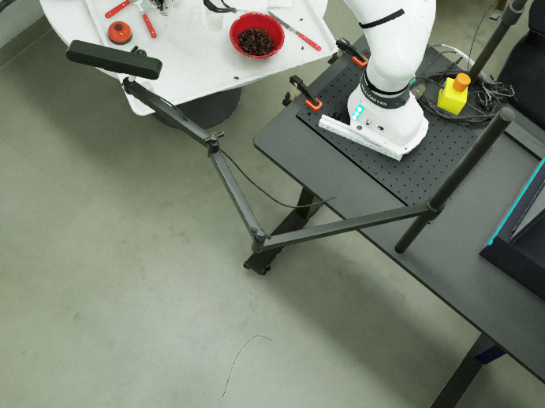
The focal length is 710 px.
the red bowl @ [260, 20] depth from viewpoint:
2.17 m
the red bowl @ [260, 20] measured width:
0.16 m
